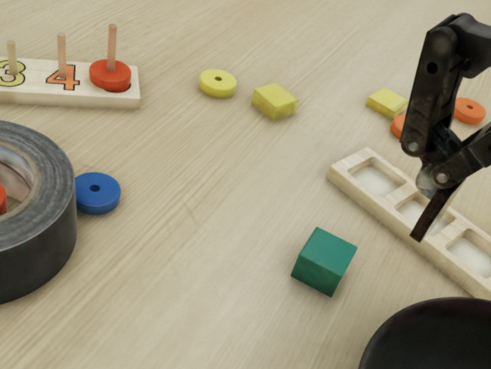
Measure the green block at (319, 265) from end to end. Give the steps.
Actual span ≈ 4.1 cm
Opposite edges: (309, 286), (336, 236)
Span in the image = √((336 − 309)² + (286 − 236)²) = 57 px
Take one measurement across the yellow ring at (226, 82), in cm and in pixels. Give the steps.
Actual span ≈ 3.6 cm
Opposite edges: (199, 79), (236, 87)
Span in the image = √((236 − 199)² + (87 − 79)²) = 38 px
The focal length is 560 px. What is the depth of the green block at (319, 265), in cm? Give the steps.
Distance = focal length × actual span / span in the image = 560 × 4.1 / 57 = 40.3 cm
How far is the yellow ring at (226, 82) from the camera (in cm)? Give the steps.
Distance = focal length × actual span / span in the image = 560 × 3.6 / 38 = 53.1 cm
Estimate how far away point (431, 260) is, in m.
0.43
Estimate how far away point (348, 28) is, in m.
0.69
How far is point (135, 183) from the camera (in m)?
0.44
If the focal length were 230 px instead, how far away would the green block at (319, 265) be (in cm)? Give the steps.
Distance = focal length × actual span / span in the image = 230 × 4.1 / 57 = 16.5 cm
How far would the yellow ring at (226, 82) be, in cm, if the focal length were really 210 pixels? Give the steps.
Distance = focal length × actual span / span in the image = 210 × 3.6 / 38 = 19.9 cm
